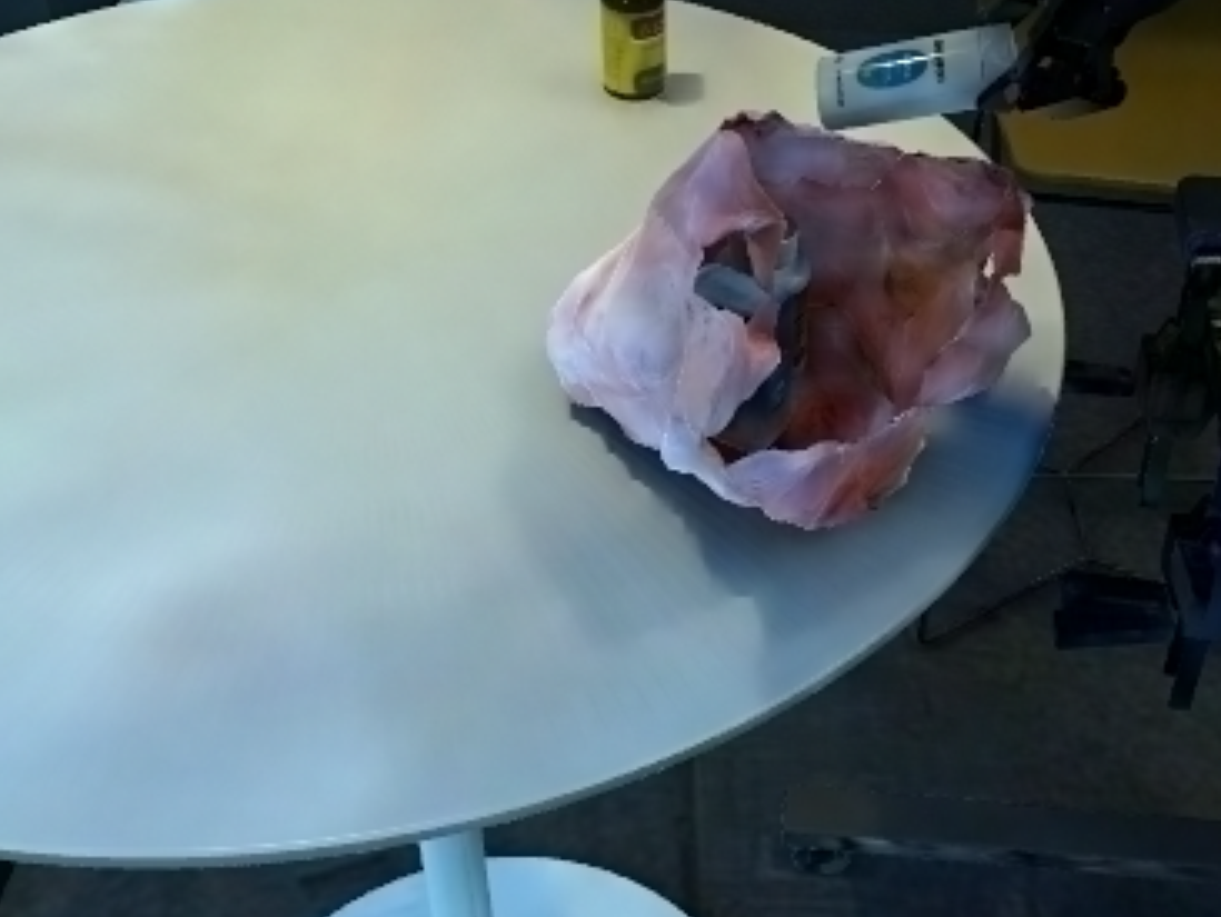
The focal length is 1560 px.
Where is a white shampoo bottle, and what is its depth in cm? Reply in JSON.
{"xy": [925, 75], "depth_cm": 87.1}
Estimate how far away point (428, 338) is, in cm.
94.4
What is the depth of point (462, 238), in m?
1.033
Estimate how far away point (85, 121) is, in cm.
112.7
